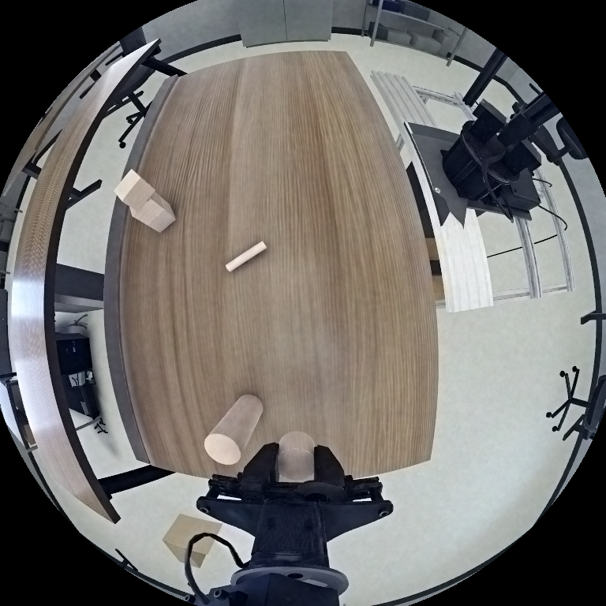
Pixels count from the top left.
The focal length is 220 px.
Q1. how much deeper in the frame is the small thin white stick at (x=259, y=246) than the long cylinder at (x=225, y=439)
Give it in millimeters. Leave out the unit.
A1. 91

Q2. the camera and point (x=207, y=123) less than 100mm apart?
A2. Nope

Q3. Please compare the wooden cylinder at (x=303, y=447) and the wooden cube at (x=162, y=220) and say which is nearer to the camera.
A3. wooden cylinder

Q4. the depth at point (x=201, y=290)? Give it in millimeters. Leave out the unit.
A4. 231

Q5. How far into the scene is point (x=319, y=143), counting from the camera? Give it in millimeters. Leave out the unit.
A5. 240

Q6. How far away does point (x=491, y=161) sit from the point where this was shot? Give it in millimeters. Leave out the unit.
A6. 150

